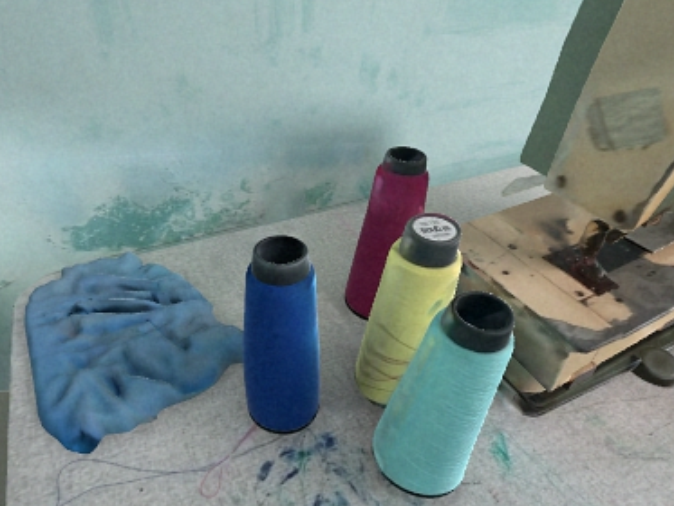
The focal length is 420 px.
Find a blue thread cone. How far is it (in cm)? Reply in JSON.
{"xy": [288, 403], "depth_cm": 31.8}
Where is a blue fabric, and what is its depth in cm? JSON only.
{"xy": [100, 367], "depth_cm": 36.8}
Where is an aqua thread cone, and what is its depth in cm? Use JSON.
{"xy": [443, 436], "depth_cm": 25.8}
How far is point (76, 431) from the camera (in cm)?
33.0
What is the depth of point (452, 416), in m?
0.247
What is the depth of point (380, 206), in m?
0.366
